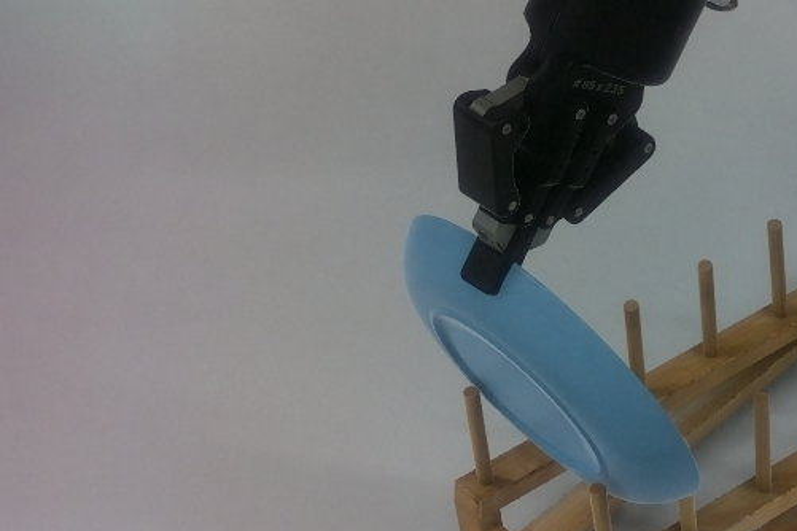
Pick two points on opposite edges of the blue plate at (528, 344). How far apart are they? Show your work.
Real size ≈ 18.8 cm
Edge pixels: (407, 232), (676, 500)
Apparent size = sqrt((676 - 407)^2 + (500 - 232)^2) = 380 px
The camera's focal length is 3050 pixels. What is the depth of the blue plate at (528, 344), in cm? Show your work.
Depth = focal length * real size / apparent size = 3050 * 18.8 / 380 = 150.9 cm
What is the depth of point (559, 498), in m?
1.747
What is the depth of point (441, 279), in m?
1.486
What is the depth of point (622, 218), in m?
1.883
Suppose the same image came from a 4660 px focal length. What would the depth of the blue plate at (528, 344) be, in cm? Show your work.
Depth = focal length * real size / apparent size = 4660 * 18.8 / 380 = 230.5 cm
